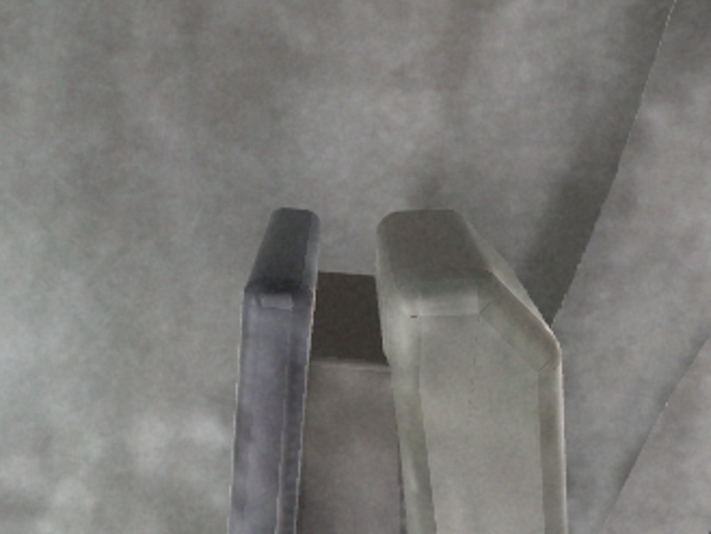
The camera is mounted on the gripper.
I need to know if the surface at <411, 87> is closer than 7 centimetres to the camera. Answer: No
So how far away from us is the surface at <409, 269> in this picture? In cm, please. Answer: Roughly 7.0 centimetres from the viewpoint.
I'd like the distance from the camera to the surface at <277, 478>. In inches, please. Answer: About 2.9 inches from the camera.
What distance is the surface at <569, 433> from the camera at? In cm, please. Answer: That's 10.3 centimetres.
